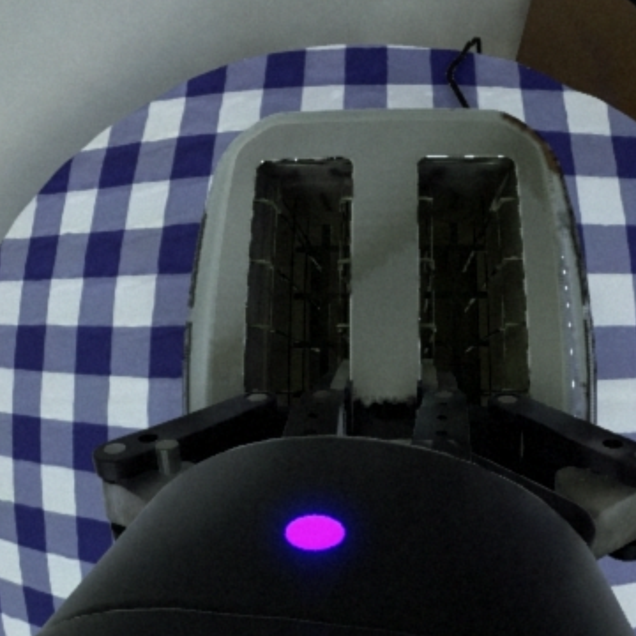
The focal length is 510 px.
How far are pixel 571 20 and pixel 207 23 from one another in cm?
64.9

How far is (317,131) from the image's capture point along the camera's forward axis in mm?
179

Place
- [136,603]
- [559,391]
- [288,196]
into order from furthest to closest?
1. [288,196]
2. [559,391]
3. [136,603]

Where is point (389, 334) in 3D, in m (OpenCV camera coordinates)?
(0.023, 0.005, 0.164)

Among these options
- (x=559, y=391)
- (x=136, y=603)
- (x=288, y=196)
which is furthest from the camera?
(x=288, y=196)

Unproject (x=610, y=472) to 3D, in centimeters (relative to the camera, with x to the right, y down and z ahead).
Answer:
(6.1, 3.5, 9.4)

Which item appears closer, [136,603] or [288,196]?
[136,603]

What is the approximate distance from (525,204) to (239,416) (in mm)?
116

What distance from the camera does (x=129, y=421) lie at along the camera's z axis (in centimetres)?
41.9

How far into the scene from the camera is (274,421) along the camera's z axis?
144mm

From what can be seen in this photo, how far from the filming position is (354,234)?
0.562ft

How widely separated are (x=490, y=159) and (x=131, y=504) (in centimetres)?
16.2

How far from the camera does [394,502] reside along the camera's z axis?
0.148 ft

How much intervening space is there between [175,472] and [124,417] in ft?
1.117

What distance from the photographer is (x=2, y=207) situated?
57.0 centimetres

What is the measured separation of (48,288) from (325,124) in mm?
387

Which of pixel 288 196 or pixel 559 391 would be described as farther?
pixel 288 196

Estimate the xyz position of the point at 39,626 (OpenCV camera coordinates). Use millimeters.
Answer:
(-294, 311, 408)

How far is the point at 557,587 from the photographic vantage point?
0.037 meters

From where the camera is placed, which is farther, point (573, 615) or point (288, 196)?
point (288, 196)

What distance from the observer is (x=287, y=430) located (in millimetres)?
115

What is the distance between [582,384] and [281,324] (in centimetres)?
13.2

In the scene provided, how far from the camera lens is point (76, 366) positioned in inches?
17.20
